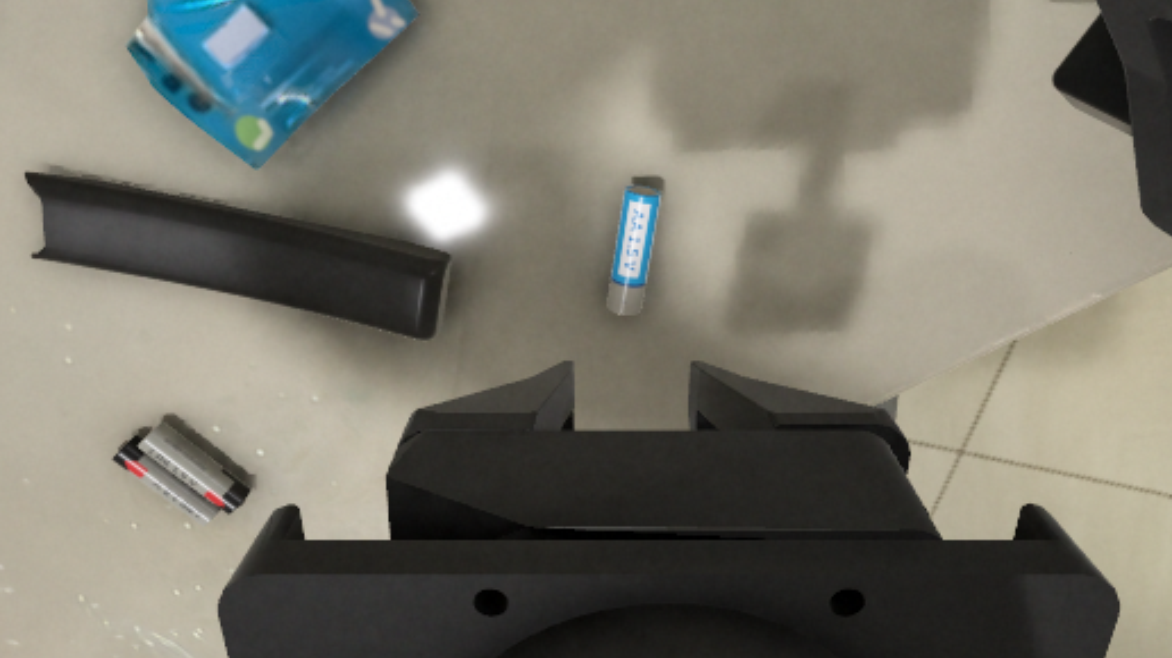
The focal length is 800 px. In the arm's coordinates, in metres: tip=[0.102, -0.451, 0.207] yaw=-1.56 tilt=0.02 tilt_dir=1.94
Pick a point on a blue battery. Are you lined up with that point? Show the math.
Blue battery: pixel (637, 225)
Going straight down, the gripper lands at: (626, 235)
Gap right in the picture ≈ 0.004 m
Gap up in the picture ≈ 0.004 m
Picture right, in the arm's axes = (cos(yaw), sin(yaw)) = (cos(-1.56), sin(-1.56)) = (0.011, -1.000)
Picture up, in the arm's axes = (-sin(yaw), cos(yaw)) = (1.000, 0.011)
Move = gap right × picture right + gap up × picture up = 0.004 × (0.011, -1.000) + 0.004 × (1.000, 0.011) = (0.004, -0.004) m
Goal = tip + move = (0.102, -0.451) + (0.004, -0.004) = (0.106, -0.455) m
Length of the move = √(0.004² + (-0.004)²) = 0.006 m
Lined up (within 0.02 m)? 0.006 < 0.02, so yes
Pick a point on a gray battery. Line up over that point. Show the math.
Gray battery: pixel (173, 445)
Going straight down, the gripper lands at: (626, 235)
Gap right in the picture ≈ -0.193 m
Gap up in the picture ≈ -0.097 m
Picture right, in the arm's axes = (cos(yaw), sin(yaw)) = (cos(-1.56), sin(-1.56)) = (0.011, -1.000)
Picture up, in the arm's axes = (-sin(yaw), cos(yaw)) = (1.000, 0.011)
Move = gap right × picture right + gap up × picture up = -0.193 × (0.011, -1.000) + (-0.097) × (1.000, 0.011) = (-0.099, 0.192) m
Goal = tip + move = (0.102, -0.451) + (-0.099, 0.192) = (0.003, -0.259) m
Length of the move = √((-0.099)² + 0.192²) = 0.216 m
Already lined up (within 0.02 m)? 0.216 ≥ 0.02, so no
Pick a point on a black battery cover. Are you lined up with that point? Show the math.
Black battery cover: pixel (273, 252)
Going straight down, the gripper lands at: (626, 235)
Gap right in the picture ≈ -0.134 m
Gap up in the picture ≈ -0.009 m
Picture right, in the arm's axes = (cos(yaw), sin(yaw)) = (cos(-1.56), sin(-1.56)) = (0.011, -1.000)
Picture up, in the arm's axes = (-sin(yaw), cos(yaw)) = (1.000, 0.011)
Move = gap right × picture right + gap up × picture up = -0.134 × (0.011, -1.000) + (-0.009) × (1.000, 0.011) = (-0.010, 0.134) m
Goal = tip + move = (0.102, -0.451) + (-0.010, 0.134) = (0.092, -0.317) m
Length of the move = √((-0.010)² + 0.134²) = 0.134 m
Lined up (within 0.02 m)? 0.134 ≥ 0.02, so no
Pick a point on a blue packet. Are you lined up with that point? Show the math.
Blue packet: pixel (228, 62)
Going straight down, the gripper lands at: (626, 235)
Gap right in the picture ≈ -0.137 m
Gap up in the picture ≈ 0.062 m
Picture right, in the arm's axes = (cos(yaw), sin(yaw)) = (cos(-1.56), sin(-1.56)) = (0.011, -1.000)
Picture up, in the arm's axes = (-sin(yaw), cos(yaw)) = (1.000, 0.011)
Move = gap right × picture right + gap up × picture up = -0.137 × (0.011, -1.000) + 0.062 × (1.000, 0.011) = (0.060, 0.138) m
Goal = tip + move = (0.102, -0.451) + (0.060, 0.138) = (0.162, -0.313) m
Length of the move = √(0.060² + 0.138²) = 0.150 m
Lined up (within 0.02 m)? 0.150 ≥ 0.02, so no
